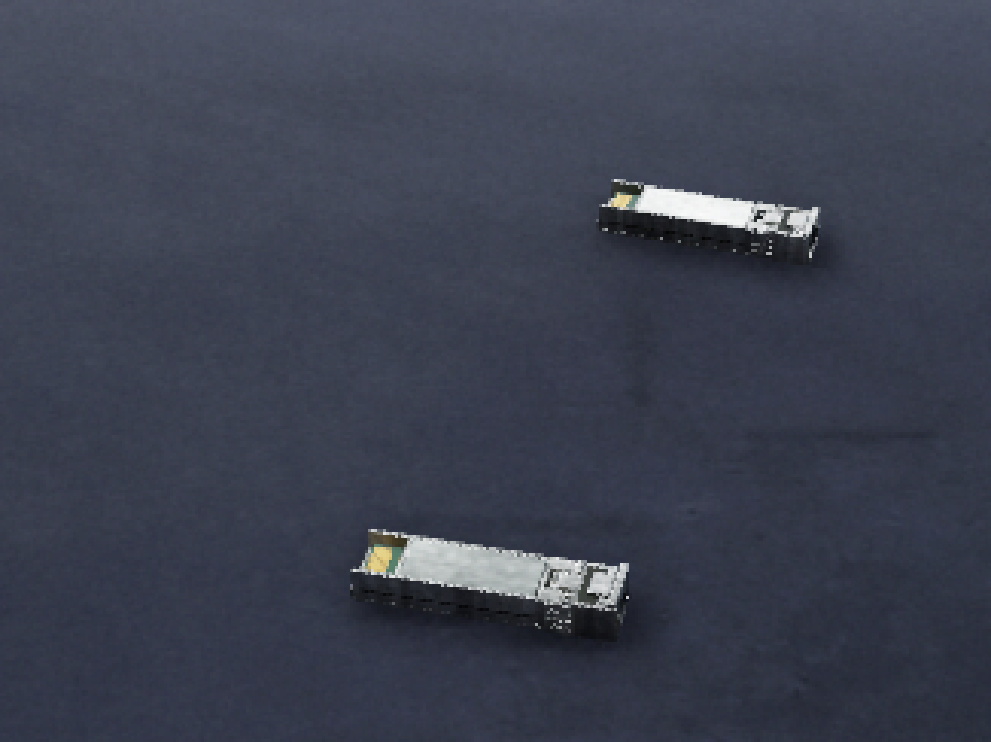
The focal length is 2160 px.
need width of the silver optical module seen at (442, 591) About 1.5 centimetres
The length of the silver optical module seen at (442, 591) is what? About 5.7 centimetres
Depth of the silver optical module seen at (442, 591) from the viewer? About 44.3 centimetres
